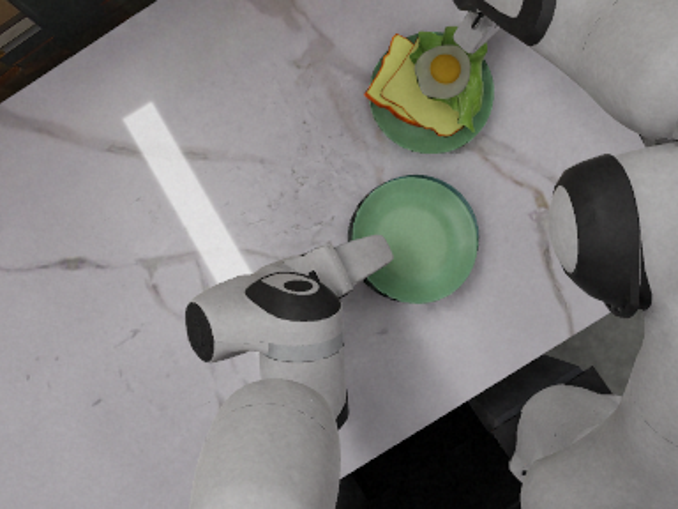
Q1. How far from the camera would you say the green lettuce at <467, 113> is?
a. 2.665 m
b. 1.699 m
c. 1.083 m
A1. c

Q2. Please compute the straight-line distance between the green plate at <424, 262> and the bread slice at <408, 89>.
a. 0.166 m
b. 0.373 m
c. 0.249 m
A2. c

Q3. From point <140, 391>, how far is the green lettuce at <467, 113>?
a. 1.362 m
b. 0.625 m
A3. b

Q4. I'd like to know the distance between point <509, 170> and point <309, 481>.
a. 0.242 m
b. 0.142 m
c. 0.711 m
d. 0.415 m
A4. c

